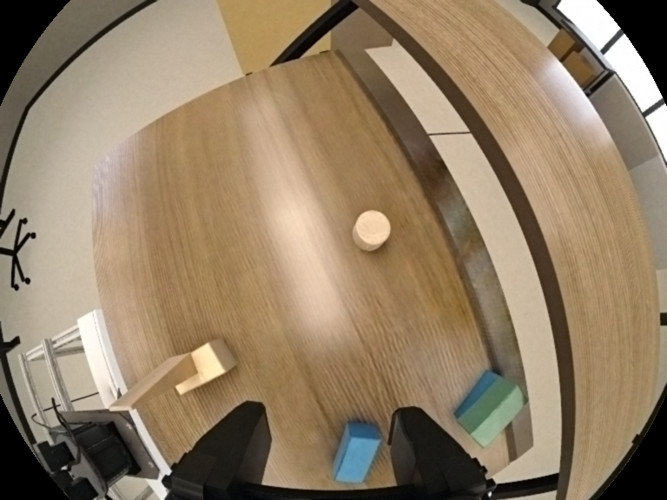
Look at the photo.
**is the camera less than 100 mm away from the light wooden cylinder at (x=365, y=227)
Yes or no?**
no

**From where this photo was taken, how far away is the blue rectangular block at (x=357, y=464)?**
roughly 17.1 cm

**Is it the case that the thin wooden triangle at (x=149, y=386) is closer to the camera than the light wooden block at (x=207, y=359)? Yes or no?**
yes

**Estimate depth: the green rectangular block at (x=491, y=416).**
roughly 15.0 cm

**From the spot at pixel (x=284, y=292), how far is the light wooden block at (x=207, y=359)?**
roughly 9.5 cm

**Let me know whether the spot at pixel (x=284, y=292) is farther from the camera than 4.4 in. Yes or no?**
yes

